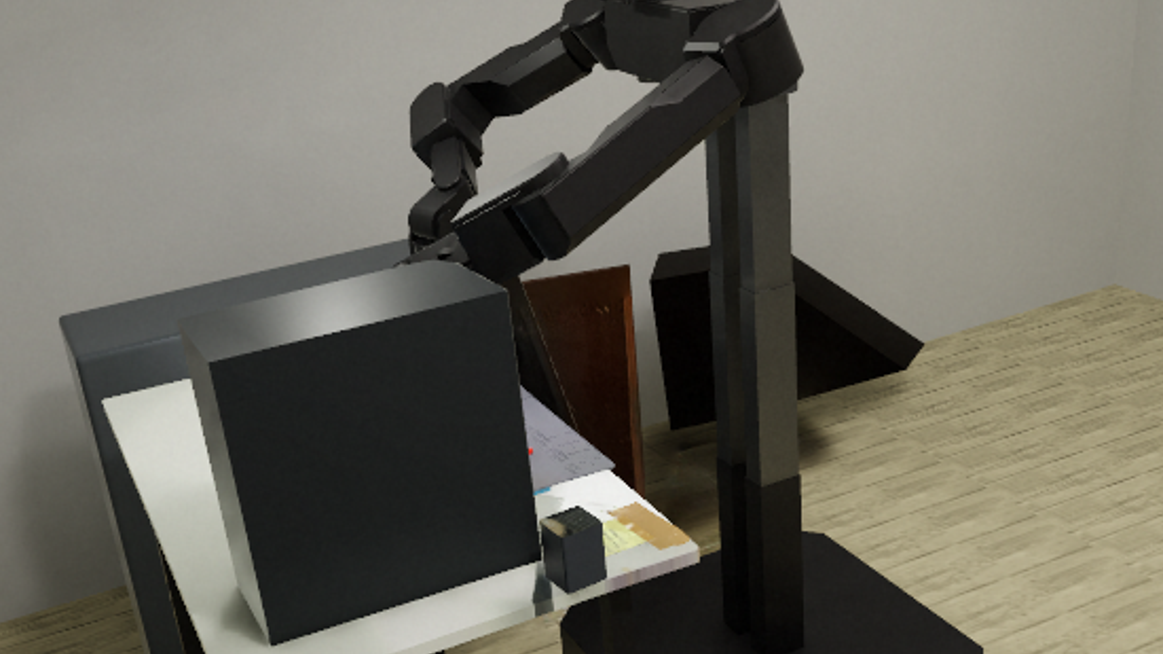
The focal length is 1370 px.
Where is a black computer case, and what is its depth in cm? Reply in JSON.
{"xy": [385, 434], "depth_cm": 154.7}
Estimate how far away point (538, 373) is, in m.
2.802
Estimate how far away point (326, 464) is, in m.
1.528
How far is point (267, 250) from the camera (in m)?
3.247
